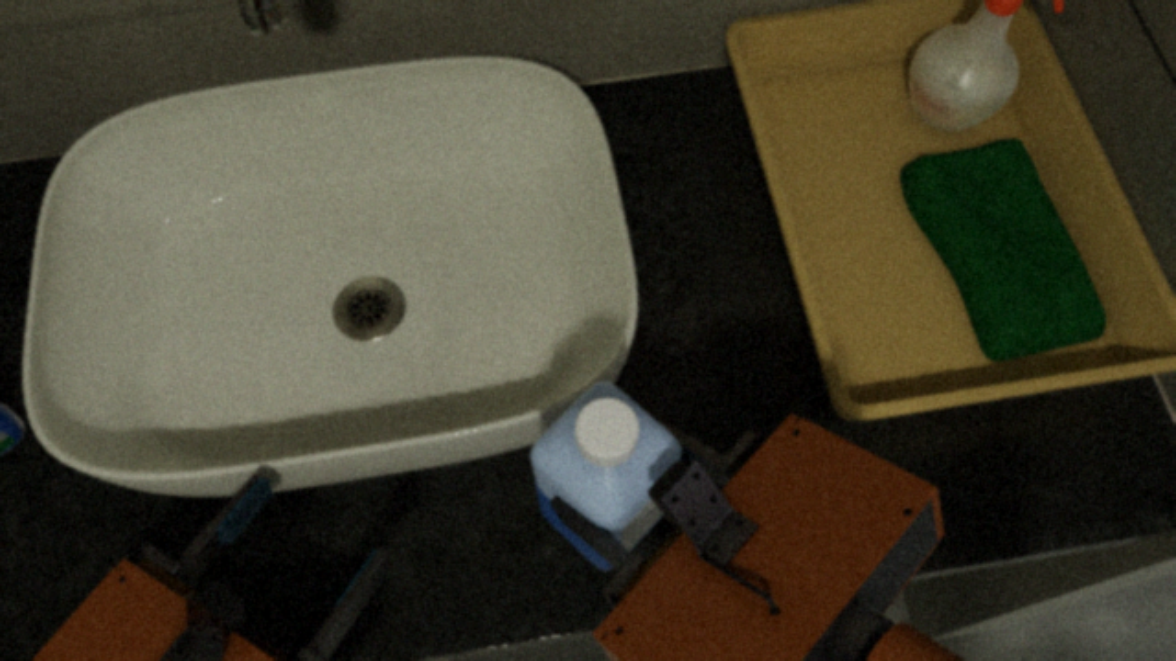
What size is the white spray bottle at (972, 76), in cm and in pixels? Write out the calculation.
Physical size ≈ 9.4 cm
Endpoints: (942, 27), (995, 113)
Apparent size = sqrt((995 - 942)^2 + (113 - 27)^2) = 101 px
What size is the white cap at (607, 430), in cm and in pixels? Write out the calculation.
Physical size ≈ 3.6 cm
Endpoints: (607, 396), (607, 465)
Apparent size = 465 - 396 = 69 px
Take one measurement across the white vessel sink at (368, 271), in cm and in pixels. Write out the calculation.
Physical size ≈ 46.4 cm
Endpoints: (26, 320), (628, 234)
Apparent size = sqrt((628 - 26)^2 + (320 - 234)^2) = 608 px
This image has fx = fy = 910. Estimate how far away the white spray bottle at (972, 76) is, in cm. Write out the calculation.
Distance from the camera = focal length * physical size / apparent size = 910 * 9.4 / 101 = 84.7 cm
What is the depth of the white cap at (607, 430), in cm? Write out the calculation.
Distance from the camera = focal length * physical size / apparent size = 910 * 3.6 / 69 = 47.5 cm
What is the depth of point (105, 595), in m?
0.537
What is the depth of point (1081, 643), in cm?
141.6
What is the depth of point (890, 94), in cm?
90.4
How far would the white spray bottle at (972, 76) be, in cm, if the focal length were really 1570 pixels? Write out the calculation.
Distance from the camera = focal length * physical size / apparent size = 1570 * 9.4 / 101 = 146.1 cm
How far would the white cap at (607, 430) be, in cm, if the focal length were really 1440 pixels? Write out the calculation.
Distance from the camera = focal length * physical size / apparent size = 1440 * 3.6 / 69 = 75.1 cm
